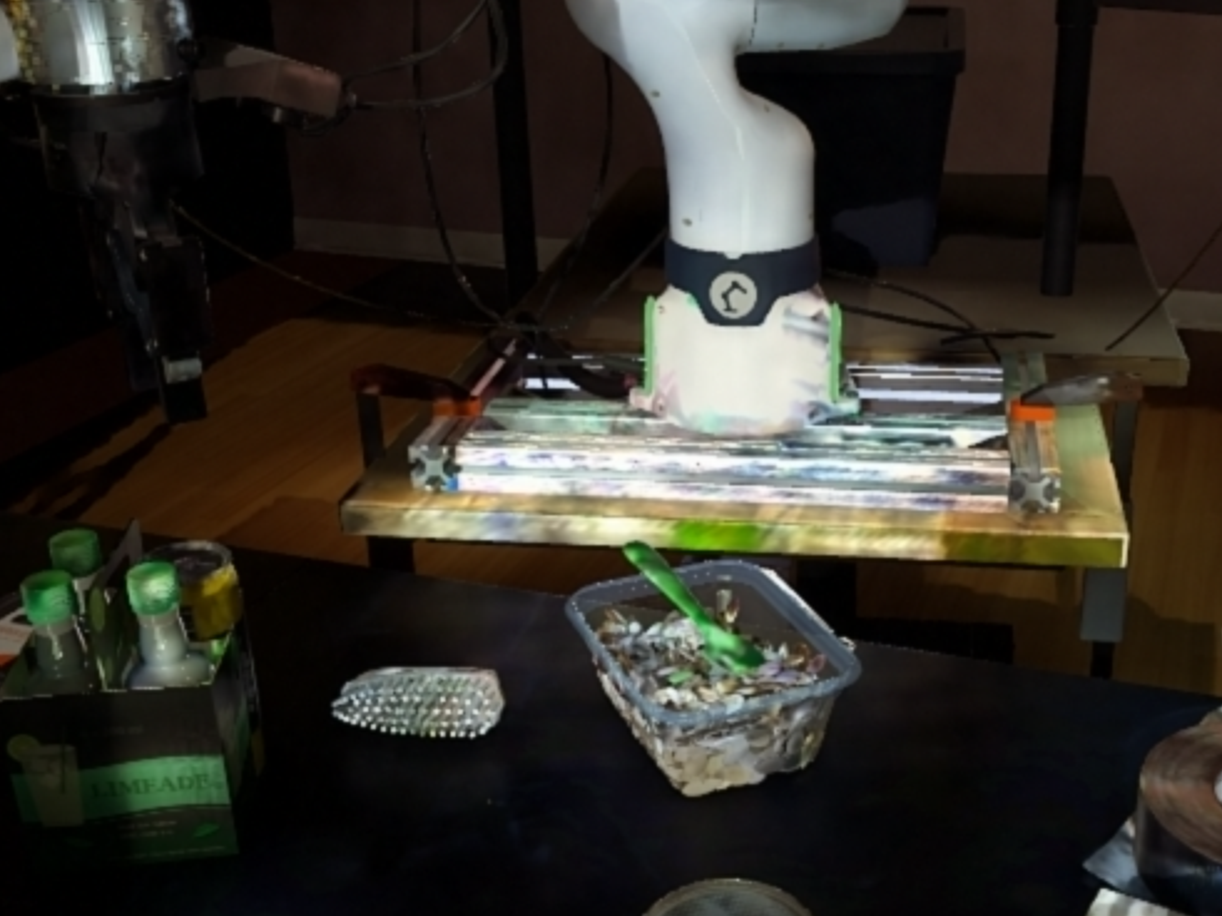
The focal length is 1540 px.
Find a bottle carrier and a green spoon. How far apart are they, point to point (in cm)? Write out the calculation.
Bottle carrier: pixel (165, 802), depth ≈ 84.9 cm
Green spoon: pixel (718, 643), depth ≈ 98.7 cm
Difference across the image ≈ 31.0 cm
Depth difference = 98.7 - 84.9 = 13.8 cm
Total distance = sqrt(difference across the image^2 + depth difference^2) = sqrt(31.0^2 + 13.8^2) = 33.9 cm
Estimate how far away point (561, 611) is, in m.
1.134
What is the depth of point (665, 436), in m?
1.258
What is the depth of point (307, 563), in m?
1.208
